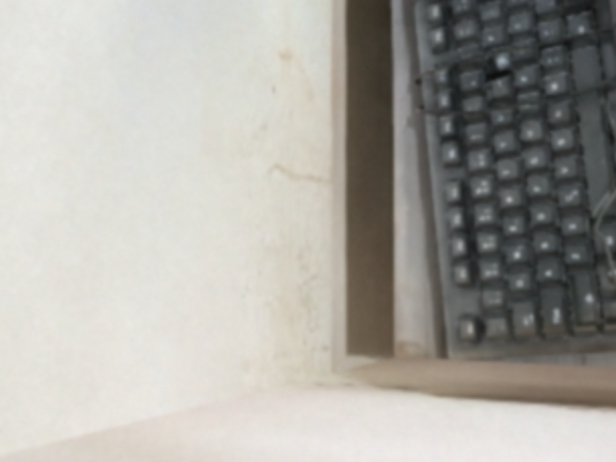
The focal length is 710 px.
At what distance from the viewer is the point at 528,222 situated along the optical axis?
18.41 inches

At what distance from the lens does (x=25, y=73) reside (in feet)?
1.11

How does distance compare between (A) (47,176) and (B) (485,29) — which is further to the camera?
(B) (485,29)

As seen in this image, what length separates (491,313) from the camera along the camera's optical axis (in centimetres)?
47.9

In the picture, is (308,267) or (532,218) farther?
(308,267)

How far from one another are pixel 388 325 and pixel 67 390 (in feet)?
1.56

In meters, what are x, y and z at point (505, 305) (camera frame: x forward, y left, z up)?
(0.467, -0.131, -0.050)

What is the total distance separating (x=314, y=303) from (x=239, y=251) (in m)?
0.13

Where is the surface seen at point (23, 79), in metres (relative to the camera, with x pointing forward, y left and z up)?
(0.339, 0.133, 0.071)

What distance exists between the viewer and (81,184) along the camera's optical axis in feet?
1.22

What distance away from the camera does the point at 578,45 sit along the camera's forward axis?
46.2 cm

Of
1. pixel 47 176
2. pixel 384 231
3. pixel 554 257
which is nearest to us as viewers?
pixel 47 176

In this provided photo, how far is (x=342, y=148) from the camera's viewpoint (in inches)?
26.72

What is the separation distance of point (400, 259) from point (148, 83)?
0.22 m

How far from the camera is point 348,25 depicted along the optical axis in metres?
0.70

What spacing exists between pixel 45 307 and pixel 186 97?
0.558 feet

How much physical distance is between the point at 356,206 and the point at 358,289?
0.270 ft

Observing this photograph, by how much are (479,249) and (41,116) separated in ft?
0.93

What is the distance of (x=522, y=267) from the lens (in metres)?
0.47

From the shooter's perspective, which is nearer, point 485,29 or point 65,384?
point 65,384

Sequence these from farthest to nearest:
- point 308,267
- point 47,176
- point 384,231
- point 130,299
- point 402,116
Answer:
point 384,231 > point 308,267 > point 402,116 > point 130,299 > point 47,176

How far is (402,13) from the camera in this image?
542mm

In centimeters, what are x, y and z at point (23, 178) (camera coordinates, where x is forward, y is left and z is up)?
(33.7, 13.3, 2.4)
